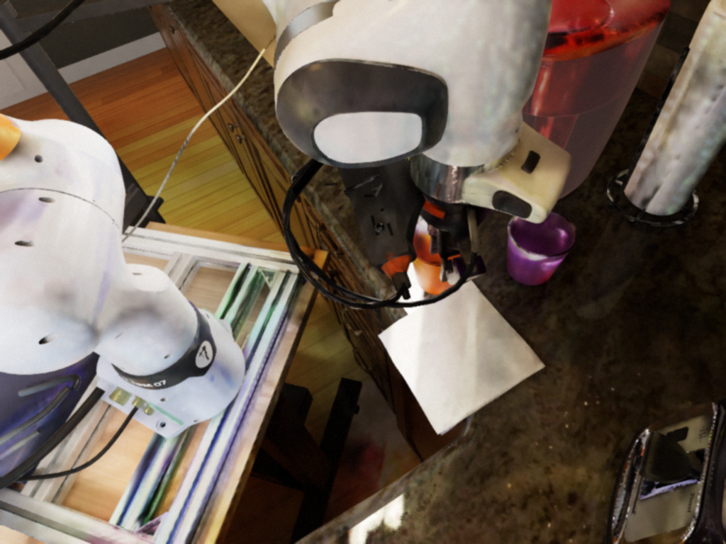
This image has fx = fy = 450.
Checking: how far is the paper towel holder @ (659, 109) from my camera right now?
=> About 21.0 inches
What's the camera depth reading for the spot at (66, 425)?
=> About 23.7 inches
What's the depth to the white paper napkin @ (447, 379)?
=> About 21.8 inches
Is the camera more than 20 inches away from the purple cup @ (540, 240)? Write 1 for yes and 0 for no.
=> 1
Is the spot at (461, 72) or is the spot at (262, 183) the farther one from the camera?
=> The spot at (262, 183)
